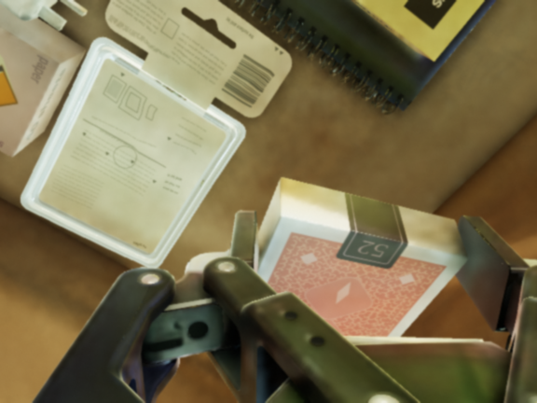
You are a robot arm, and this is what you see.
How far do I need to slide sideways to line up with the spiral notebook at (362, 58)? 2.3 cm to the right
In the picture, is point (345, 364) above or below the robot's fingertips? below
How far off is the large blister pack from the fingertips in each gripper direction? 11.0 cm to the left, then 1.9 cm up, then 11.6 cm forward
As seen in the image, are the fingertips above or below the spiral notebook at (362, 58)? below
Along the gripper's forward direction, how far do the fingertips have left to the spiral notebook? 13.0 cm
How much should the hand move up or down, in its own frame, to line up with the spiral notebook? 4.8 cm up
